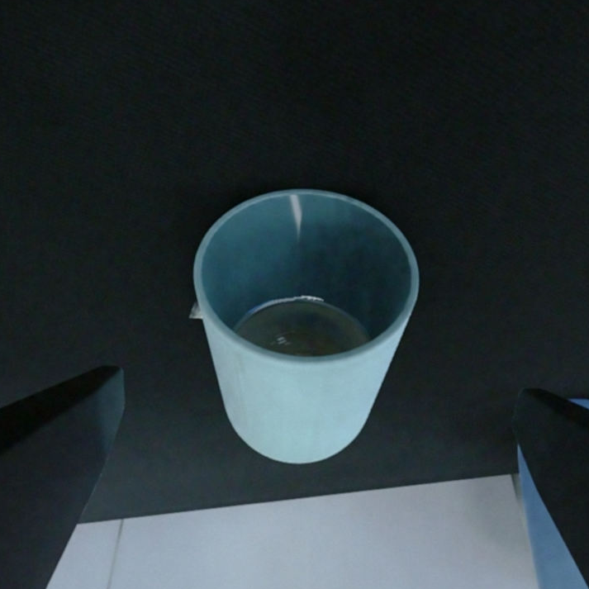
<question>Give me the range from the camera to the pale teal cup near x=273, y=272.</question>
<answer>21.3 centimetres</answer>
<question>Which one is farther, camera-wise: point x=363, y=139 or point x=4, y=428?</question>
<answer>Point x=363, y=139</answer>
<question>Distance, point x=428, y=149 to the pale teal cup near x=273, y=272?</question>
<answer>7.8 centimetres</answer>
